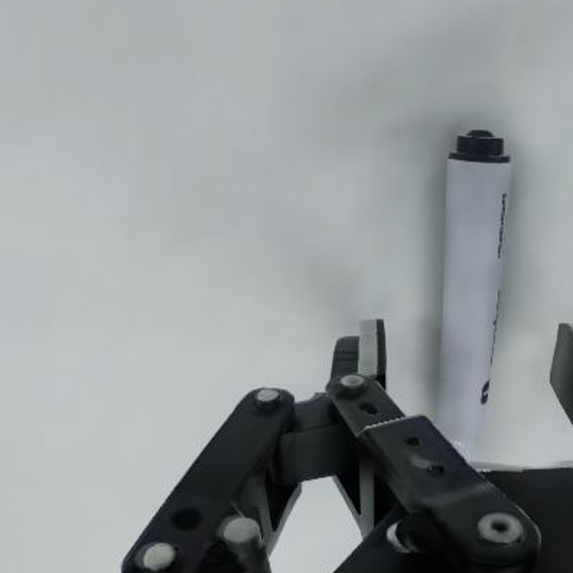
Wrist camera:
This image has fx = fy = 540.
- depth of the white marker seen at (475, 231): 141mm
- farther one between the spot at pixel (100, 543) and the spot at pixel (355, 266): the spot at pixel (100, 543)
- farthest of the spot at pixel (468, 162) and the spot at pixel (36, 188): the spot at pixel (36, 188)
